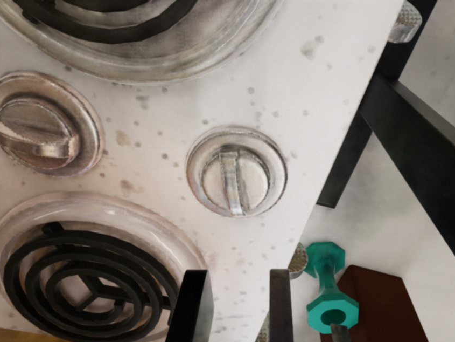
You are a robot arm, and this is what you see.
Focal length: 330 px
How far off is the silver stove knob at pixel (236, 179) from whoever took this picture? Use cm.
~15.5 cm
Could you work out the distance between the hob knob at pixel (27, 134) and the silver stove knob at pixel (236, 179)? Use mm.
~95 mm
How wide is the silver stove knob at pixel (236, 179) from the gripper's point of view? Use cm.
~3.6 cm
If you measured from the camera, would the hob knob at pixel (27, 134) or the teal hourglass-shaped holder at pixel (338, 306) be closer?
the hob knob
